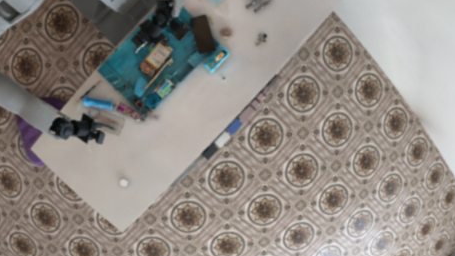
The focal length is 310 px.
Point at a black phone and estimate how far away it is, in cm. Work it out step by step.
Position in the image: (201, 34)
Opposite edges: (197, 16), (207, 52)
Apparent size = sqrt((207 - 197)^2 + (52 - 16)^2) = 37 px
Real size: about 16.6 cm
Depth = focal length * real size / apparent size = 310 * 16.6 / 37 = 139.1 cm
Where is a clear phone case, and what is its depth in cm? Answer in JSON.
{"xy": [115, 119], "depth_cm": 131.1}
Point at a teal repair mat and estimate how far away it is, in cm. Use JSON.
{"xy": [114, 64], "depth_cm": 129.8}
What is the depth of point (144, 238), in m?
2.117
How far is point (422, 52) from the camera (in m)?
1.660
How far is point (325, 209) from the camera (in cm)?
228.3
